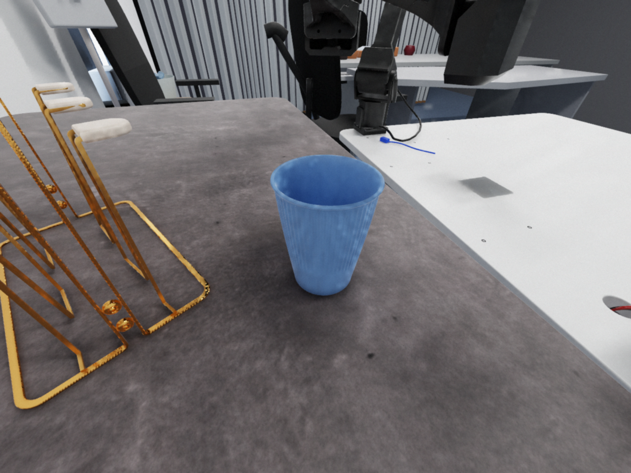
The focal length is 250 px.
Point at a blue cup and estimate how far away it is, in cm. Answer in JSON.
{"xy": [322, 192], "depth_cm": 23.2}
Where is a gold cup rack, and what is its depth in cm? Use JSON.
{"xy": [86, 131], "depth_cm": 13.4}
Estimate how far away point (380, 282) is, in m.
0.244
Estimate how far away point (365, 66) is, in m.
0.505
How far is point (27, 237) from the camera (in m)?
0.289
